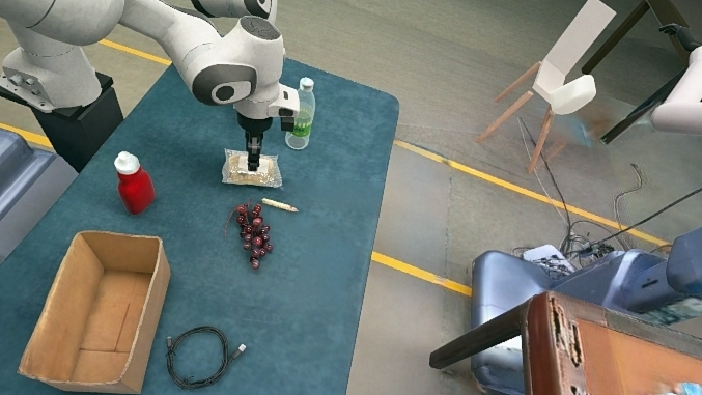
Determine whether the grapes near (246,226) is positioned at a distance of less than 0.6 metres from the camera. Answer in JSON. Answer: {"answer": false}
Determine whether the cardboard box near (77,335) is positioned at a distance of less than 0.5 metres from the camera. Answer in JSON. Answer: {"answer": false}
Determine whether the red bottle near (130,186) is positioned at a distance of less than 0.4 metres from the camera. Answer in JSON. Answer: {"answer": false}
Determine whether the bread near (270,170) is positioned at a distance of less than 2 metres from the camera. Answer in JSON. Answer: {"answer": true}
